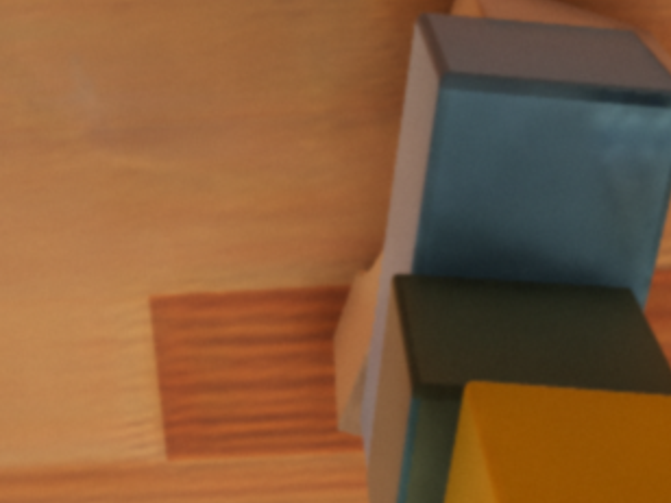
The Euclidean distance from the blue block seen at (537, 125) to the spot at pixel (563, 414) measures 0.039 m.
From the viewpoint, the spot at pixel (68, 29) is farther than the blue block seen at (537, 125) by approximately 0.054 m.
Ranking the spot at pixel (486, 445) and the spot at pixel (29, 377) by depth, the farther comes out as the spot at pixel (29, 377).
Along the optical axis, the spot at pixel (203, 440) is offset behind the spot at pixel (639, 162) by 0.080 m.
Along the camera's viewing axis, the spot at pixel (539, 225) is 0.169 m out.
